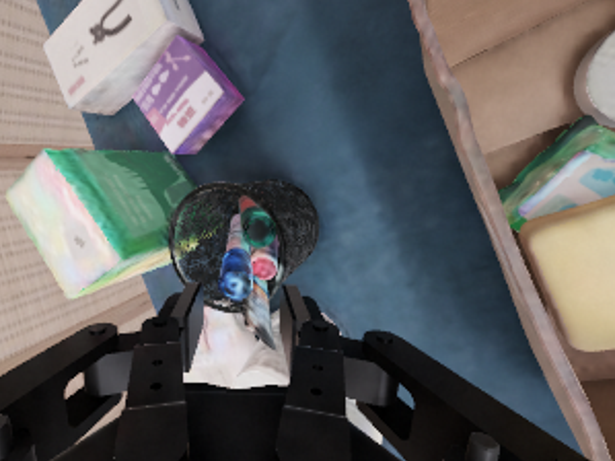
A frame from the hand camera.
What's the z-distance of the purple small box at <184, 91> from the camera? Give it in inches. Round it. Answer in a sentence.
In this image, the depth of the purple small box at <184, 91> is roughly 11 inches.
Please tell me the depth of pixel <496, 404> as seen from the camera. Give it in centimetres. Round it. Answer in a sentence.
Measured from the camera, pixel <496, 404> is 9 centimetres away.
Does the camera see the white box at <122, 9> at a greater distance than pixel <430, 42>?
yes
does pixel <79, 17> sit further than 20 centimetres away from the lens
yes
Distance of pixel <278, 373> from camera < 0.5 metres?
yes
